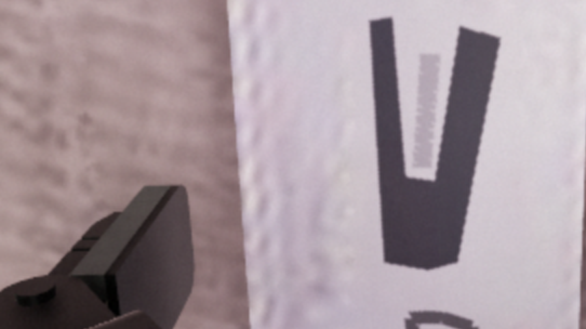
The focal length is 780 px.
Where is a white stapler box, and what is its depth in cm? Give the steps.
Position in the image: (400, 127)
Edges: (236, 139), (585, 130)
Apparent size = √((585 - 236)² + (139 - 130)²) = 349 px
Physical size ≈ 6.2 cm
Distance = focal length × physical size / apparent size = 780 × 6.2 / 349 = 13.9 cm
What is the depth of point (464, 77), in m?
0.135
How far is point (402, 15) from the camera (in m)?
0.132
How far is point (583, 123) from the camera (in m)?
0.137
